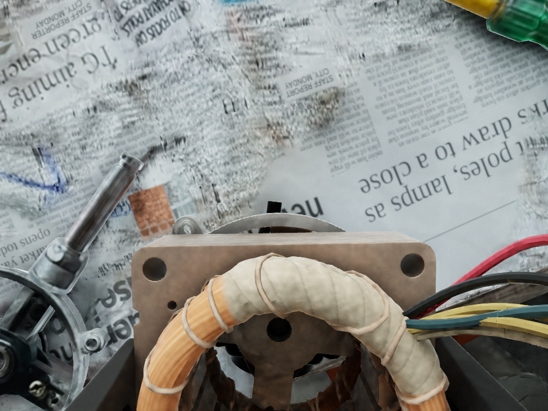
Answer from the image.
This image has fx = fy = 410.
> Depth estimate for the point at (x=321, y=85), please. (in meters)
Roughly 0.179 m.
> Depth estimate for the point at (x=93, y=10), please. (in meters)
Roughly 0.177 m.
> Depth estimate for the point at (x=81, y=190), please. (in meters)
Roughly 0.182 m.
> Depth estimate for the point at (x=172, y=258), please. (in meters)
Roughly 0.099 m.
> Depth estimate for the point at (x=540, y=166), please. (in meters)
Roughly 0.181 m.
> Depth estimate for the point at (x=502, y=44), please. (in meters)
Roughly 0.177 m.
> Tell me if the point at (x=516, y=192) is nearer to the camera than 0.3 m.
yes
> Calculate the distance from the point at (x=81, y=190) to the point at (x=321, y=85). (in meters)
My estimate is 0.116 m.
